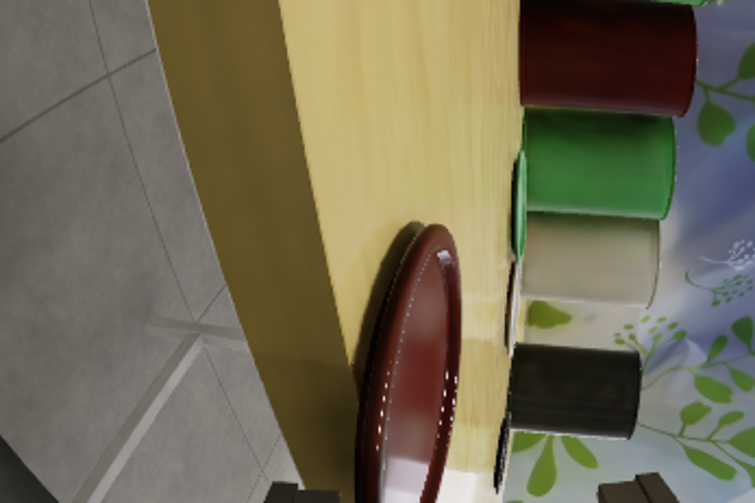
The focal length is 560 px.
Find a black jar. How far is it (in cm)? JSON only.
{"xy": [608, 393], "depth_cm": 54.8}
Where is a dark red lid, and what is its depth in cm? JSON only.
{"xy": [401, 456], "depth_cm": 12.3}
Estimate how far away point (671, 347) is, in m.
0.83
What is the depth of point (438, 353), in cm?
15.7
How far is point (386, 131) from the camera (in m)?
0.10
